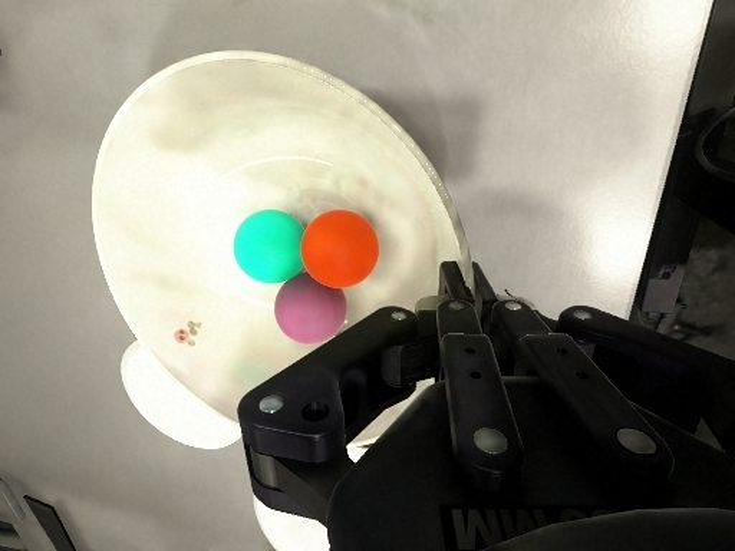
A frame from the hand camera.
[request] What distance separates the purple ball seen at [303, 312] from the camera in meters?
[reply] 0.21
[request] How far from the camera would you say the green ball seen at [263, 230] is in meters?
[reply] 0.20
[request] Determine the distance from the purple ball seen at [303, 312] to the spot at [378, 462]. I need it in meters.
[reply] 0.13
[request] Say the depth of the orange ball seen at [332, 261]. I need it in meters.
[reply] 0.19
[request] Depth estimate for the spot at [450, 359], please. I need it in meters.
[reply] 0.10
